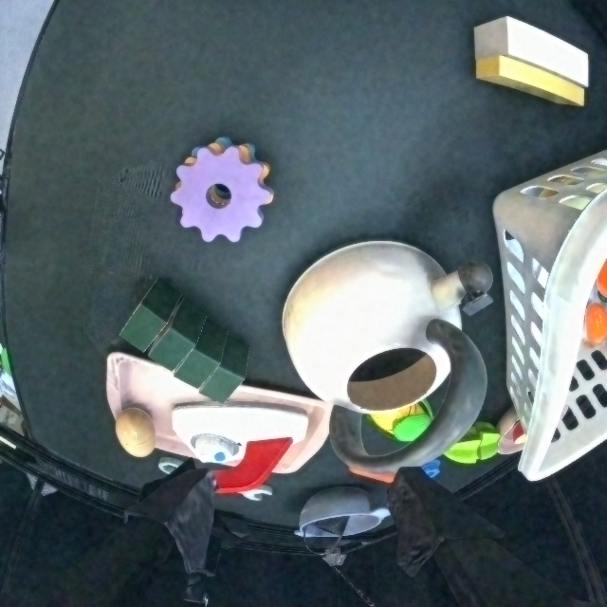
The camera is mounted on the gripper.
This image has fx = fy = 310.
- The dark green block near <172, 336>, left or right of the fingertips, and how much? In mm, please.
- left 82 mm
- Measure the sideways offset of the purple toy gear from the jaws. In mm, please.
- left 55 mm
- You're looking through the wrist camera. How would you move to aim straight at the grey pot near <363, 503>? In mm, please.
- right 81 mm and down 279 mm
- Give the lateral move that would center the gripper on the white rectangular block near <531, 38>. In mm, please.
- right 122 mm
- fingertips to the white kettle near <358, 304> under 200 mm? Reply YES or NO.
- YES
